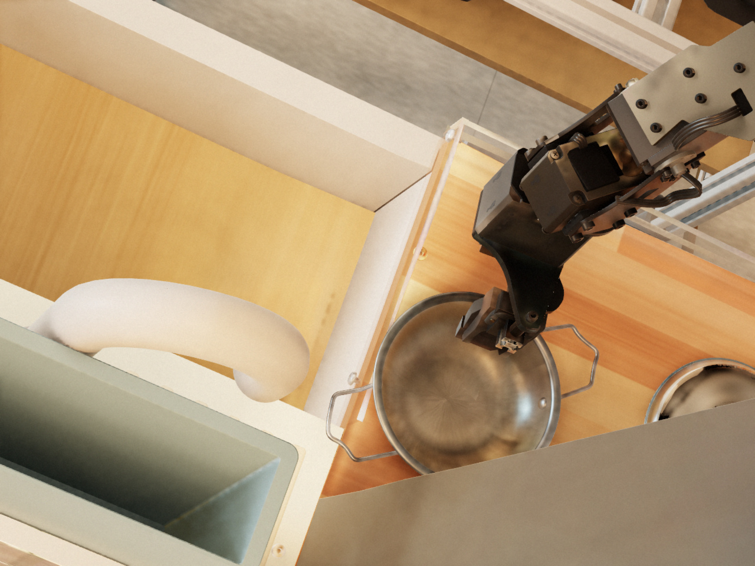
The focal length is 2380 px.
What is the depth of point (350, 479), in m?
1.142
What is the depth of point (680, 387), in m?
1.202
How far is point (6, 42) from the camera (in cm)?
123.5
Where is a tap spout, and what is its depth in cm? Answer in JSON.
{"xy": [164, 311], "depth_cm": 89.7}
